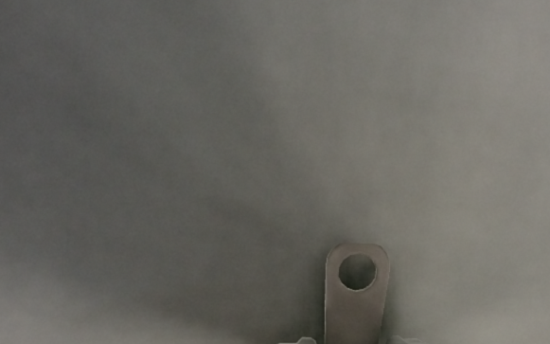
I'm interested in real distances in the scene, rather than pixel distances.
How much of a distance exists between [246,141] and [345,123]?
0.01 metres

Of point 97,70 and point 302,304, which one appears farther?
point 302,304

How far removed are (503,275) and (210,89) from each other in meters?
0.05

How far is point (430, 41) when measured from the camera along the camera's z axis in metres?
0.08

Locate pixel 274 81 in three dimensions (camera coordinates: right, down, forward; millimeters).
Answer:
(0, -11, 85)

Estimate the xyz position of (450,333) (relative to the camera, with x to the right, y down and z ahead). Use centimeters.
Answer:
(2.8, 2.6, 11.0)

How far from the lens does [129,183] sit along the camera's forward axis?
0.09m

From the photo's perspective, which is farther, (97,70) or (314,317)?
(314,317)

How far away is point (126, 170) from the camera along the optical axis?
0.305 feet

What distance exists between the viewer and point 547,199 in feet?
0.31

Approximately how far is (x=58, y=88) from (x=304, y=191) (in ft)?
0.11

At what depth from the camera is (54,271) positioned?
4.05 inches

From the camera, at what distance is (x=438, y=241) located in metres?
0.10

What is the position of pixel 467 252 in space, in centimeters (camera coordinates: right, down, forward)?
(2.8, 1.2, 10.0)

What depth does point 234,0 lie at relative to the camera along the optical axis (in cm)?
8.0

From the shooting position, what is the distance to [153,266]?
0.10 meters

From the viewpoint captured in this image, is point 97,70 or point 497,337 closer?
point 97,70

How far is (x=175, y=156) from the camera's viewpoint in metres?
0.09

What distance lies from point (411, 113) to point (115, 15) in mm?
37

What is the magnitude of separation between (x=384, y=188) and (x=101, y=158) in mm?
38

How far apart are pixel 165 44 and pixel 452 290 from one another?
5.6cm
